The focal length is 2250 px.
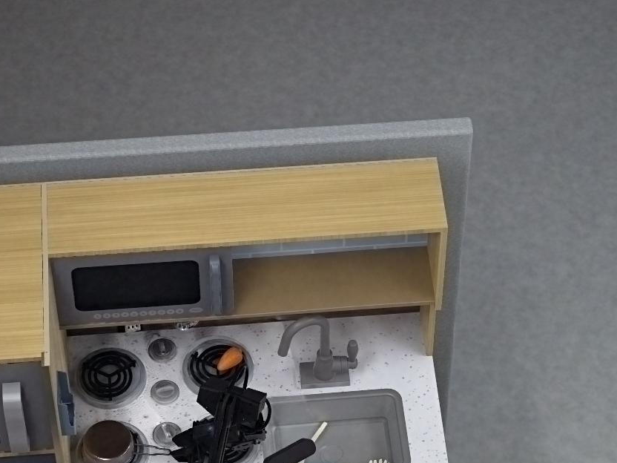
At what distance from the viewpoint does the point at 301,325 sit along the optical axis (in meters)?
4.053

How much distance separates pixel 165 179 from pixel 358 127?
372 mm

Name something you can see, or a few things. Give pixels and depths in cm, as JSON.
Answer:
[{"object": "tap spout", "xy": [315, 319], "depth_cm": 406.1}, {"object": "metal pot", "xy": [107, 443], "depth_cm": 407.1}, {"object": "microwave door", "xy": [182, 275], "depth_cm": 392.6}]

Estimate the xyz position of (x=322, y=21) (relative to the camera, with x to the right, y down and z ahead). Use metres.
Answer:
(0.034, -0.526, 5.637)

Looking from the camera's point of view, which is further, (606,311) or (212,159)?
(606,311)

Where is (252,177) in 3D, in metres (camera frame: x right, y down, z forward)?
(-0.098, -0.094, 3.940)

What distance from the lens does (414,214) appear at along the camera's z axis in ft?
12.758

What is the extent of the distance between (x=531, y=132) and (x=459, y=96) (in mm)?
205

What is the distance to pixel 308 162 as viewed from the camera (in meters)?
4.077

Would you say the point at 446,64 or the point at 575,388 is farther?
the point at 446,64

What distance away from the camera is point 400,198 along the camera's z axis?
12.833 feet

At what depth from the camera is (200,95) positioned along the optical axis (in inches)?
215.74

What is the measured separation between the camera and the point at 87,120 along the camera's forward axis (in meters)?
5.427

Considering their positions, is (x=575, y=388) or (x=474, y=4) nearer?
(x=575, y=388)

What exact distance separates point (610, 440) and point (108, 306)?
1.375 meters

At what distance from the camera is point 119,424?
13.439 feet

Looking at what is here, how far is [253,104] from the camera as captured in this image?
215.05 inches

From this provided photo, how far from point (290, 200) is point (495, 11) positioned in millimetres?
1891
